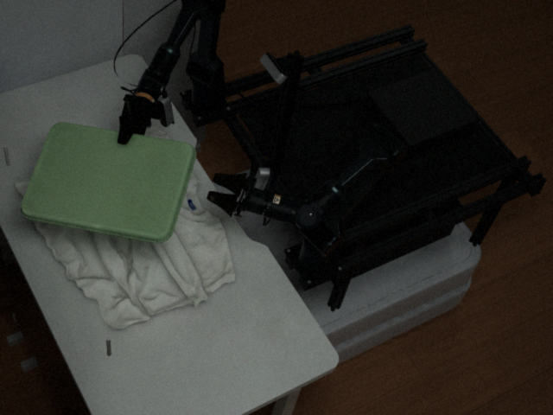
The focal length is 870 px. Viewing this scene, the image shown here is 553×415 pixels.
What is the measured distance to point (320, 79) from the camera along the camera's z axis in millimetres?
2659

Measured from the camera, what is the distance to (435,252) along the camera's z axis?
9.464 ft

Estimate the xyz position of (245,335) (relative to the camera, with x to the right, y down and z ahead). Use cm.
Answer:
(-7.6, 31.7, 216.6)

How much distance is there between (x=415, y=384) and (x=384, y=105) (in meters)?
1.010

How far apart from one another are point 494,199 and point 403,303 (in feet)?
1.645

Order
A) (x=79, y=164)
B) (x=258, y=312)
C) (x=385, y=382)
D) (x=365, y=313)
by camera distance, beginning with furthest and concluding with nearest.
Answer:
(x=385, y=382) > (x=365, y=313) > (x=258, y=312) > (x=79, y=164)

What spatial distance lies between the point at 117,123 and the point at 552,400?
1.757 metres

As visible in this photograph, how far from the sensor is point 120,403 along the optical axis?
2.020 metres

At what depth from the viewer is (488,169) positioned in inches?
100.94

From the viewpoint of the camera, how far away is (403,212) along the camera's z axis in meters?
2.405

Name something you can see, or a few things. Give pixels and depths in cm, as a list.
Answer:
- green tray [146, 188]: 199.5 cm

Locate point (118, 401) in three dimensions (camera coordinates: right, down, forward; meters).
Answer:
(-0.367, 0.451, 2.022)

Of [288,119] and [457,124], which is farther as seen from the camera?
[457,124]

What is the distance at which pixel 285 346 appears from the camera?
216.2 centimetres

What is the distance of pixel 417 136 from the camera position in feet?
8.234

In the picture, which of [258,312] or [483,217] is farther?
[483,217]

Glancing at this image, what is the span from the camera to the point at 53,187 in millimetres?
2017

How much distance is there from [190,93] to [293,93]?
1.558 ft
